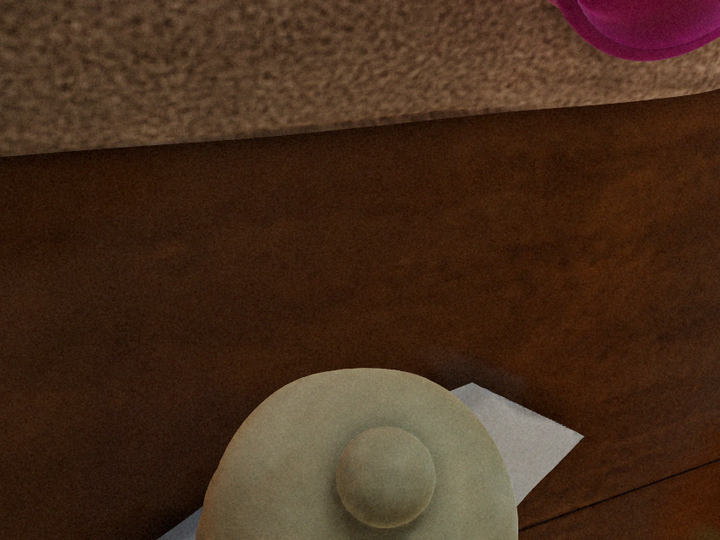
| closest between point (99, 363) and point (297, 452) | point (297, 452) |
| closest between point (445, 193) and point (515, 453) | point (445, 193) |
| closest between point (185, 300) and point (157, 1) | point (157, 1) |
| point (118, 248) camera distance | 19 cm |
